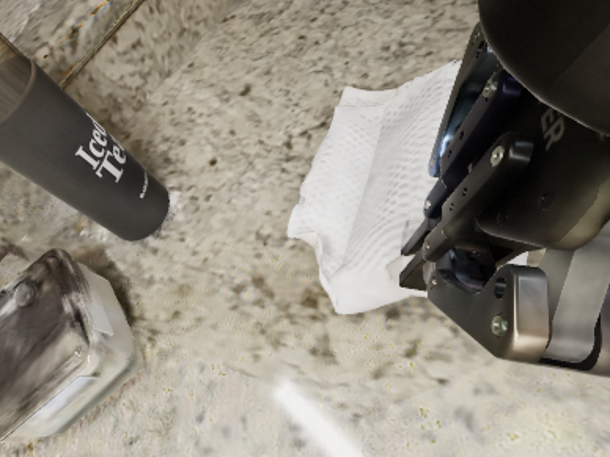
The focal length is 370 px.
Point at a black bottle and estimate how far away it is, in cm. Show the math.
Pixel: (46, 129)
Opposite edges: (11, 169), (72, 99)
Apparent size = sqrt((72 - 11)^2 + (169 - 99)^2) = 93 px
Actual size ≈ 6.7 cm
Depth = focal length * actual size / apparent size = 370 * 6.7 / 93 = 26.7 cm
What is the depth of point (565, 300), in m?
0.085
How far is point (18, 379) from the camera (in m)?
0.269
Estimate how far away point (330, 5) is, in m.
0.398
